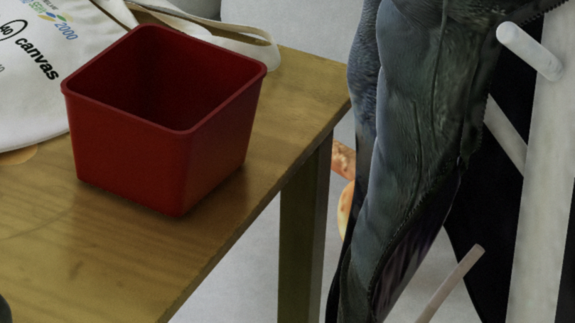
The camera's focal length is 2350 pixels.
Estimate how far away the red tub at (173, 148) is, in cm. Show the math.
Actual size ≈ 17.5 cm
Edges: (61, 82), (247, 150)
Apparent size = √((247 − 61)² + (150 − 82)²) = 198 px
Distance = focal length × actual size ÷ apparent size = 2350 × 17.5 ÷ 198 = 207.7 cm
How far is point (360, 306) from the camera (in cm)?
193.3
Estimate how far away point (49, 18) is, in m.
2.175
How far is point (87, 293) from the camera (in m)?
1.863
